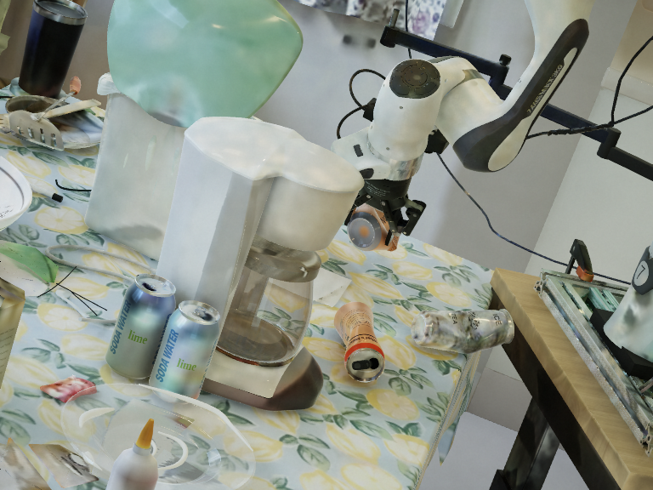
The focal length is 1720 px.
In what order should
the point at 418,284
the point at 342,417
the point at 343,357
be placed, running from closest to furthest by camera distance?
1. the point at 342,417
2. the point at 343,357
3. the point at 418,284

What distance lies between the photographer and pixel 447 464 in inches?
153.37

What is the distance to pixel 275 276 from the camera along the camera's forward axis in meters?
2.157

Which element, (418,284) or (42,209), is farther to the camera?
(418,284)

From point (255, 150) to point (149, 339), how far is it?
10.55 inches

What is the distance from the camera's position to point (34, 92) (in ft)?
9.529

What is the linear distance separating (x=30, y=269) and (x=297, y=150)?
1.438 ft

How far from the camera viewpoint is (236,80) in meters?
2.346

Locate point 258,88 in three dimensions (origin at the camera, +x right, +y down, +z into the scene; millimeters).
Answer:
(-93, -213, 2345)

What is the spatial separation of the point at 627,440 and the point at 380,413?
356 mm

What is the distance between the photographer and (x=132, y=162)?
8.082 feet

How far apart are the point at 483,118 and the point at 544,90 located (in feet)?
0.304

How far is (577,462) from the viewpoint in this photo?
96.14 inches

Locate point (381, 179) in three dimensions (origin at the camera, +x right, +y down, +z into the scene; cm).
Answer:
(7.9, -9.5, 247.6)

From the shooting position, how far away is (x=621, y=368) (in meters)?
2.523

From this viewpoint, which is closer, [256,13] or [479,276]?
[256,13]

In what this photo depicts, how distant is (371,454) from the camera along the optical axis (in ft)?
7.186

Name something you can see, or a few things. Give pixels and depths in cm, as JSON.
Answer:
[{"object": "coffee maker", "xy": [206, 253], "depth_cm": 213.4}, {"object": "orange can", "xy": [362, 355], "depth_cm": 233.6}, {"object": "silver can", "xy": [485, 332], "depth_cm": 256.0}, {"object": "soda water can", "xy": [173, 369], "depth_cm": 210.9}]
